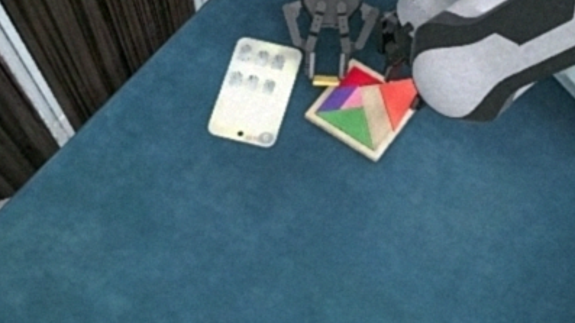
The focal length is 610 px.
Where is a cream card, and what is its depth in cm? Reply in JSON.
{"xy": [262, 83], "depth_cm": 88.7}
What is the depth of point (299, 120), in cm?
86.3
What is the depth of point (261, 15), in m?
0.939
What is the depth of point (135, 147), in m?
0.851
